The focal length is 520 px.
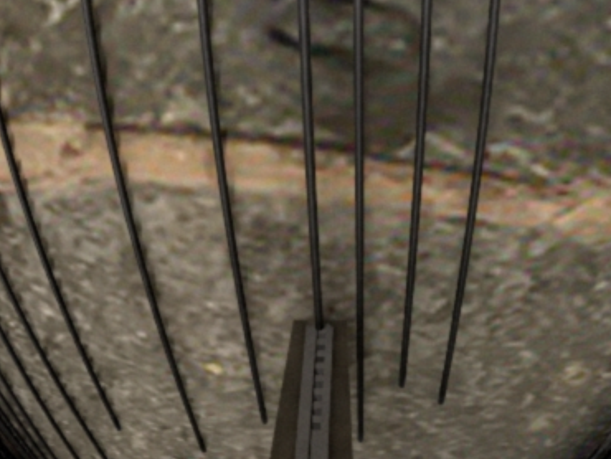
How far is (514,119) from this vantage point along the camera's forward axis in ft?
0.364

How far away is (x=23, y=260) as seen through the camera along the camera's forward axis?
14.5 centimetres

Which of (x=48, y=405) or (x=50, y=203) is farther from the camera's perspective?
(x=48, y=405)

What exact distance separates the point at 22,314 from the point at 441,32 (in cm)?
15.1

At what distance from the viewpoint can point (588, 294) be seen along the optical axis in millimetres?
139

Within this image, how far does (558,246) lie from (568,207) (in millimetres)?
13

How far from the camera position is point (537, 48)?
101mm

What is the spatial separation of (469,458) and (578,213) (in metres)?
0.120

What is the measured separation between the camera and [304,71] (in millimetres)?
96

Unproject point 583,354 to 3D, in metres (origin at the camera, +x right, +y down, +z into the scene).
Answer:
(0.093, 0.041, 0.154)

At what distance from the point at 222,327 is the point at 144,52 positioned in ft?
0.275

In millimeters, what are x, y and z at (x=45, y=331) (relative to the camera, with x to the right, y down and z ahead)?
(-90, 33, 163)

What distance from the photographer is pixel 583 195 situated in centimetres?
12.0

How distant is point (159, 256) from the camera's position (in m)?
0.141

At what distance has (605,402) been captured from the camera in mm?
169

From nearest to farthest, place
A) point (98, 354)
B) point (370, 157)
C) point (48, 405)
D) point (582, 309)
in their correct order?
point (370, 157)
point (582, 309)
point (98, 354)
point (48, 405)

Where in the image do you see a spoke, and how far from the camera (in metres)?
[314,251], 0.120 metres

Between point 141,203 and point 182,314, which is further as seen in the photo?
point 182,314
